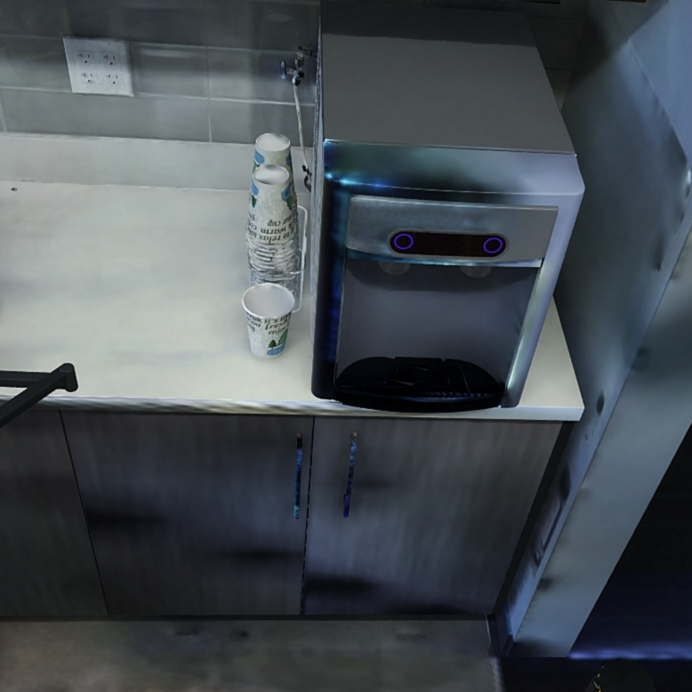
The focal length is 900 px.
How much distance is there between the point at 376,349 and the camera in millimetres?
1551

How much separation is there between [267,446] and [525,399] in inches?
18.50

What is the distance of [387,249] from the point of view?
1286 millimetres

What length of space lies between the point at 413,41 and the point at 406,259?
432mm

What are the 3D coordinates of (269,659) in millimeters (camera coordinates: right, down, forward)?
(-180, 734, 2093)

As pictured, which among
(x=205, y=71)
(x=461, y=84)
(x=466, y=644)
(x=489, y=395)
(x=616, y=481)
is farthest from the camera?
(x=466, y=644)

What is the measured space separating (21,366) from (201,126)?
24.55 inches

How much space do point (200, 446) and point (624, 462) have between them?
0.764 metres

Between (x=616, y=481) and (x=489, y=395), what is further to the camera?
(x=616, y=481)

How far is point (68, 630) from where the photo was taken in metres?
2.114

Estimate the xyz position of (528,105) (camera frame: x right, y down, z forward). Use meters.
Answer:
(0.282, -0.371, 1.382)

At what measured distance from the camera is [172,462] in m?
1.651

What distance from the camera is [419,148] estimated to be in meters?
1.277

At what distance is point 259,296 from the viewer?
1.567 meters

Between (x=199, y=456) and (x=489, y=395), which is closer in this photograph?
(x=489, y=395)

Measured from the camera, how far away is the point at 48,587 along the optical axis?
1.946 m

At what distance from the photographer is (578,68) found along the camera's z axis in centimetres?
173.2

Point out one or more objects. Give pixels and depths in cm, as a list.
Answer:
- upright paper cup (264, 318): 150.1 cm
